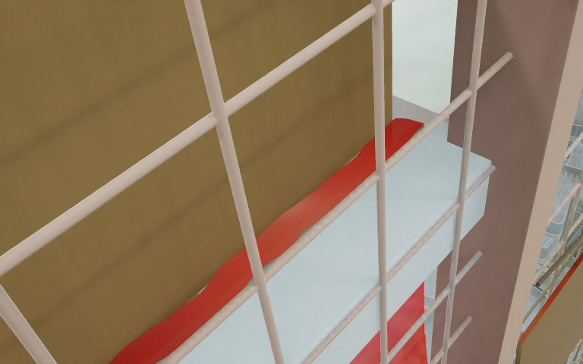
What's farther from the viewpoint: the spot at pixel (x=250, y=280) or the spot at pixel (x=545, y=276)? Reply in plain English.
Farther: the spot at pixel (x=545, y=276)

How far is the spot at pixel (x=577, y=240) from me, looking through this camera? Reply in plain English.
About 44.9 cm from the camera.

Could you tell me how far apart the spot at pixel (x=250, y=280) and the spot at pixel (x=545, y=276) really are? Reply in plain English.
I get 21.0 cm.

